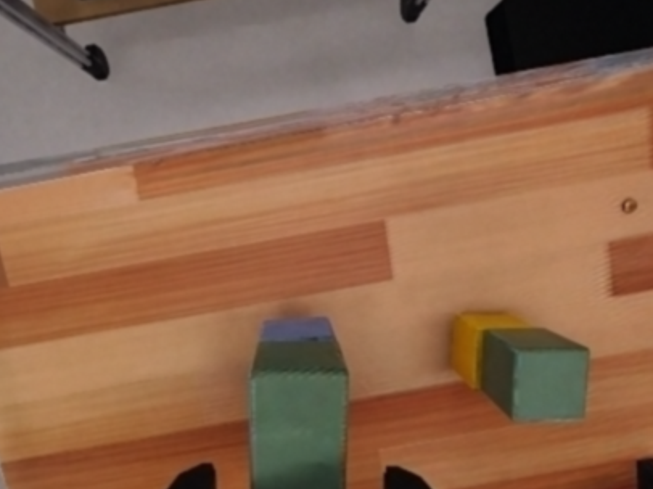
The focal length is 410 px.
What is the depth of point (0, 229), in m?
0.204
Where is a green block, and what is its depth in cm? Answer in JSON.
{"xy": [314, 465], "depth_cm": 12.6}
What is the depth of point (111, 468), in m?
0.221
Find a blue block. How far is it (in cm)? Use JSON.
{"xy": [308, 327], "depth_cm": 16.4}
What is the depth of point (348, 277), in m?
0.209
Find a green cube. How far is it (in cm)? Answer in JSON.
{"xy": [550, 390], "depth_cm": 15.8}
